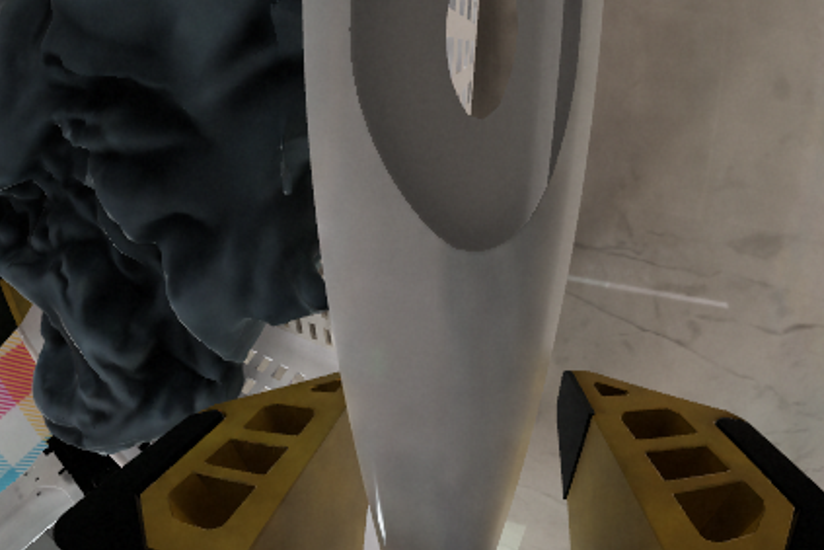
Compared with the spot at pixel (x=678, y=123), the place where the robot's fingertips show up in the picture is lower.
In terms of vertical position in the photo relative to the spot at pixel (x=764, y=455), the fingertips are further up.
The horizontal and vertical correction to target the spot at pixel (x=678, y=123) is 6 centimeters to the right and 5 centimeters up.
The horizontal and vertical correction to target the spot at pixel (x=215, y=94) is 8 centimeters to the left and 6 centimeters up.
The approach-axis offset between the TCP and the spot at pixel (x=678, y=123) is 4 centimeters.
